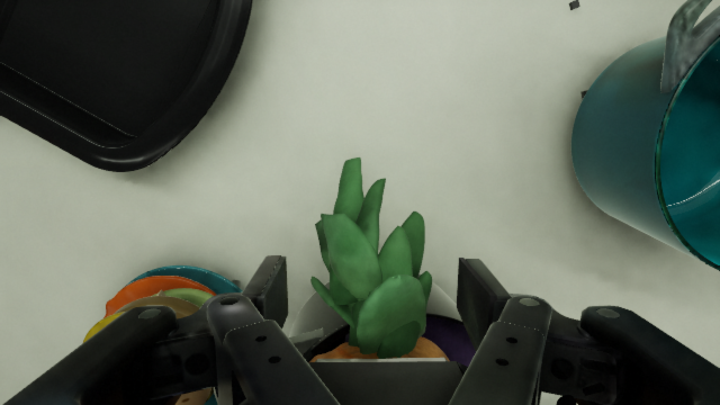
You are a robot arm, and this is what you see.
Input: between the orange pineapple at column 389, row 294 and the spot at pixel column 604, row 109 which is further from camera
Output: That's the spot at pixel column 604, row 109.
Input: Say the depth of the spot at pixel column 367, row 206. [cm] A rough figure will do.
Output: 16 cm, roughly.
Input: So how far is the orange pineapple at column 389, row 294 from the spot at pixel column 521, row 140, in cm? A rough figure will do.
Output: Straight line: 15 cm.
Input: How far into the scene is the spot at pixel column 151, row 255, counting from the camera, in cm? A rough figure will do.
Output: Approximately 26 cm.
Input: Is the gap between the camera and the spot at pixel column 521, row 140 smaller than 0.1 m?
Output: No.
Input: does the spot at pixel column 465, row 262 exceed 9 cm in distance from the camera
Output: Yes.
